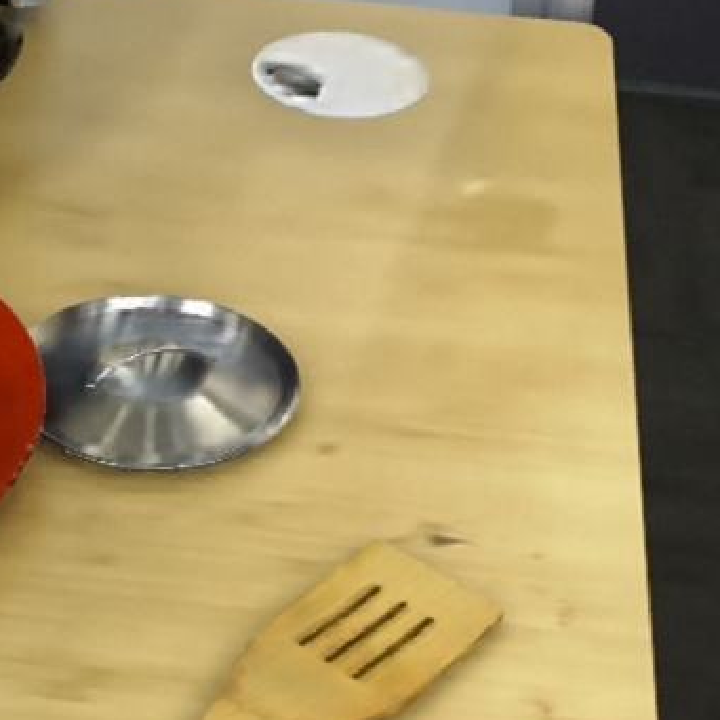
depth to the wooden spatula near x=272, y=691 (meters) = 0.70
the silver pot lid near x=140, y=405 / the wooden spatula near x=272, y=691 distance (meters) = 0.17
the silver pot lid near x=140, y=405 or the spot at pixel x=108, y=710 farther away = silver pot lid near x=140, y=405
